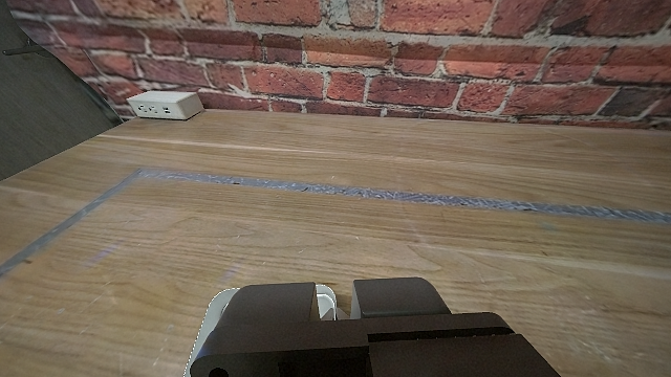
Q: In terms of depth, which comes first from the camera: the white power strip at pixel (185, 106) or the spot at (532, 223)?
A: Of the white power strip at pixel (185, 106) and the spot at (532, 223), nearest the camera position is the spot at (532, 223).
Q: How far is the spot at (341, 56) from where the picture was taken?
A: Measured from the camera, the spot at (341, 56) is 0.408 metres away.
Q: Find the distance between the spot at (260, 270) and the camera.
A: The distance from the camera to the spot at (260, 270) is 0.209 metres.
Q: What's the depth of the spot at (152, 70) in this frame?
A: The range from the camera to the spot at (152, 70) is 0.494 metres.
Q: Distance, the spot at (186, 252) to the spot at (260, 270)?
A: Measured in 3D, the distance from the spot at (186, 252) to the spot at (260, 270) is 0.095 metres.
